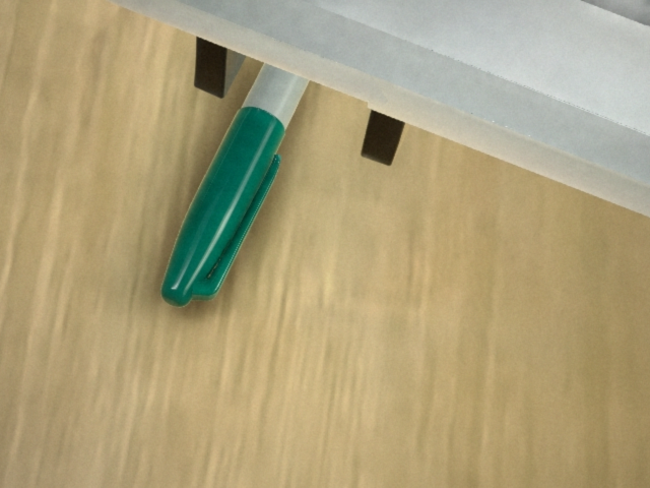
Query: Estimate how far from the lens the spot at (184, 84) is.
Result: approx. 0.396 metres
Query: What's the distance to the spot at (125, 298) from the camera position?
Result: approx. 0.372 metres
Query: Camera-to-spot at (443, 195) range?
Result: approx. 0.389 metres
Query: camera to the spot at (82, 381) distance pls
Result: approx. 0.363 metres
Query: At what distance from the camera does the spot at (308, 366) appear?
Result: approx. 0.368 metres
Query: Check: the spot at (149, 177) nearer than 0.17 metres to camera? True or false?
Result: false
